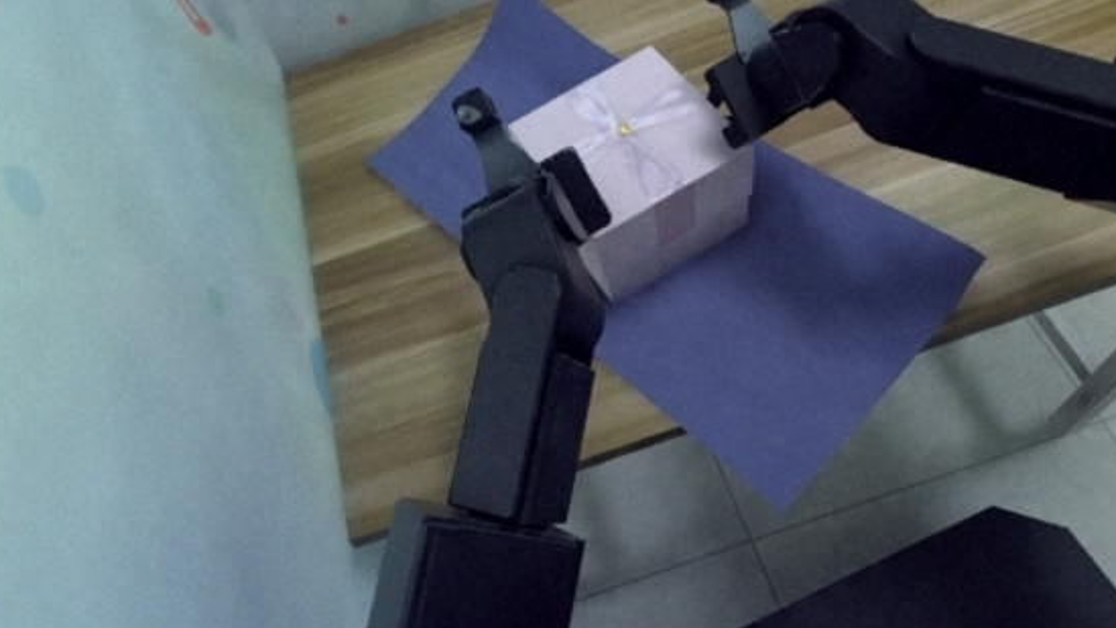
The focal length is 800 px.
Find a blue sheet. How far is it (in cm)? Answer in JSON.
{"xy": [818, 334], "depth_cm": 68.5}
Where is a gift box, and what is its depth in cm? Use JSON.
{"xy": [704, 236], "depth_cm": 73.1}
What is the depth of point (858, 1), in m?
0.533
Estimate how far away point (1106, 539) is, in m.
1.216
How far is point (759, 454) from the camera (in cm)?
65.0
